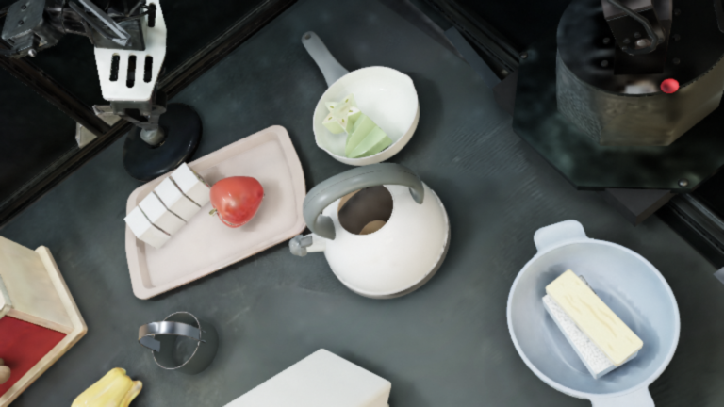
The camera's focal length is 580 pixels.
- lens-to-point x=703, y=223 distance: 46.3cm
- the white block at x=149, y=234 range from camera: 63.8cm
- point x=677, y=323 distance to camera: 40.6cm
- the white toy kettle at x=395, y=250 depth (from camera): 50.0cm
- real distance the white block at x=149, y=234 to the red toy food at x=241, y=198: 12.4cm
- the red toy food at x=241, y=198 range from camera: 59.7cm
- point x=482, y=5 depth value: 66.4cm
